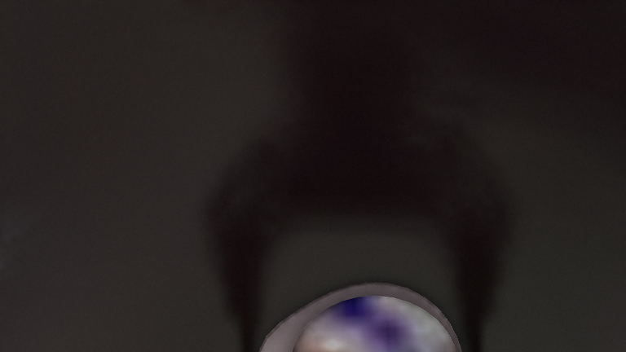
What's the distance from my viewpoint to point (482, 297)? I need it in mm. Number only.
224
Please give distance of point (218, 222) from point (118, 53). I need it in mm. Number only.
56
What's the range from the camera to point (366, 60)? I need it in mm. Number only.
203
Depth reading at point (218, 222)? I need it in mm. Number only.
220
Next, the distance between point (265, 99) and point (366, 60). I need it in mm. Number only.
30
